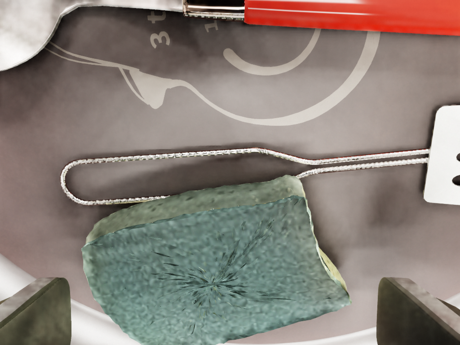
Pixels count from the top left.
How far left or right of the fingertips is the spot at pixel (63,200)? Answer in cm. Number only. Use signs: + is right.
-5.0
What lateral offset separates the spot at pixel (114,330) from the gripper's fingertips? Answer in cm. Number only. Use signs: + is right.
-3.9
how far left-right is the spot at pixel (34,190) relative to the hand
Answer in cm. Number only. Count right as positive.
-5.8
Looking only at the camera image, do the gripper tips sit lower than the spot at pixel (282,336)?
no
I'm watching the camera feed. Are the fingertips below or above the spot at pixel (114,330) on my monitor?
above
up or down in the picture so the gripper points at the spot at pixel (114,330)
down
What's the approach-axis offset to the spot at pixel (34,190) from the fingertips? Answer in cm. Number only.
0.5
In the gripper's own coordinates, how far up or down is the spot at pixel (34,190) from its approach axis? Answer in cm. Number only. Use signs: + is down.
-3.1
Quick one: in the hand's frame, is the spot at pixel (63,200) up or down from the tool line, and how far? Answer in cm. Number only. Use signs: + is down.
-2.8
